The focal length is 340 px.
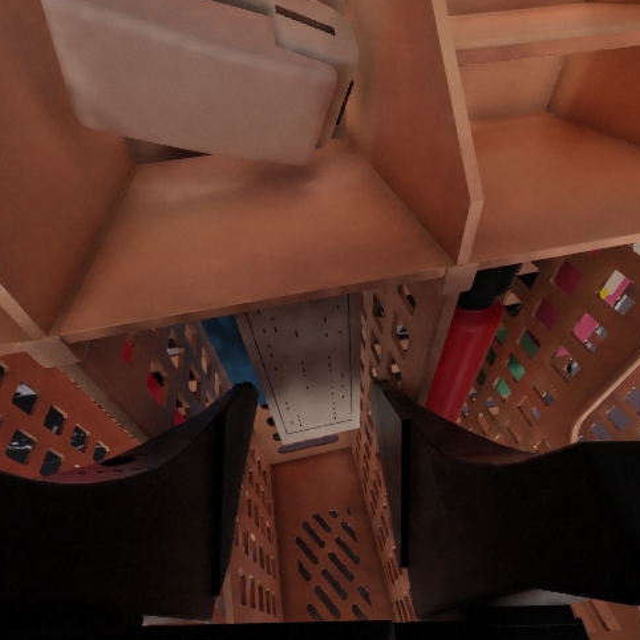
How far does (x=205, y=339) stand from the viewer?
0.562 ft

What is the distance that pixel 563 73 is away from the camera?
12.8 cm

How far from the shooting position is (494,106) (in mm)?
133

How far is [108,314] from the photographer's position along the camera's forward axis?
0.065 meters

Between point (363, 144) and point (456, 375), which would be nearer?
point (363, 144)

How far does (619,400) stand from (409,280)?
0.232 m

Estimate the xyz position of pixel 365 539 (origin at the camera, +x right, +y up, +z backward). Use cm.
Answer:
(3.7, -17.6, -25.9)

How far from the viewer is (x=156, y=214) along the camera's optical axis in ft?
0.310

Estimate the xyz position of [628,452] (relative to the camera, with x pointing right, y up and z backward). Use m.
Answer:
(0.031, -0.013, -0.032)

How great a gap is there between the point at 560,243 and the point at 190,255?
80 millimetres

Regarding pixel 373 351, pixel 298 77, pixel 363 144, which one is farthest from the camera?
pixel 373 351

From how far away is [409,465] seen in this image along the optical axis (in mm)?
94

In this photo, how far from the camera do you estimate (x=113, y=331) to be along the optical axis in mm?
63

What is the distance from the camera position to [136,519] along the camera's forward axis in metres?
0.059

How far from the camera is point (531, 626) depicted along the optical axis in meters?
0.058

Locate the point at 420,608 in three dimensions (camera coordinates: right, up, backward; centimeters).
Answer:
(2.8, -8.1, -9.0)

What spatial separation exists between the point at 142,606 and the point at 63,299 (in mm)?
60

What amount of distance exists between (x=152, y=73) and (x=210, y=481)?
0.101 meters

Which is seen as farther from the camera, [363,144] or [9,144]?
[363,144]

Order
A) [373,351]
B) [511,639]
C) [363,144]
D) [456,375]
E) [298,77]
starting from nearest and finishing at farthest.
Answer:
[511,639] < [298,77] < [363,144] < [373,351] < [456,375]

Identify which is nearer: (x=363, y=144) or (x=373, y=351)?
(x=363, y=144)

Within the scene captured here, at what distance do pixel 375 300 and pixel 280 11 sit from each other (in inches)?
3.54

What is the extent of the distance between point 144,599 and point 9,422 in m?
0.131
